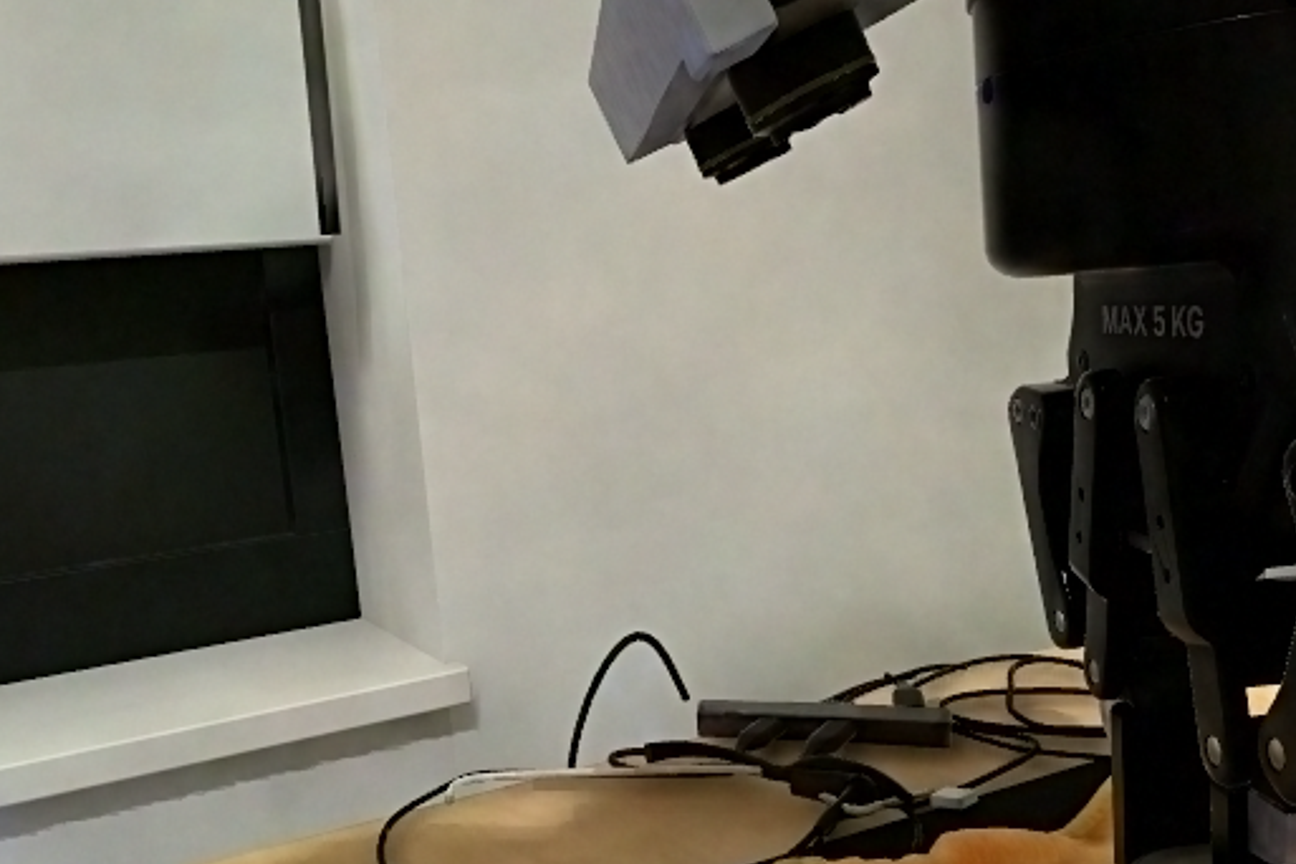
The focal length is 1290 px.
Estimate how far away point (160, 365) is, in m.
0.774
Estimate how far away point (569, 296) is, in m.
0.705
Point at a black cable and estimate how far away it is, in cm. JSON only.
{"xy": [1014, 728], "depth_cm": 56.6}
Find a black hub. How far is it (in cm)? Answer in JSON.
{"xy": [751, 733], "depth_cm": 57.4}
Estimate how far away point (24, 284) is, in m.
0.735
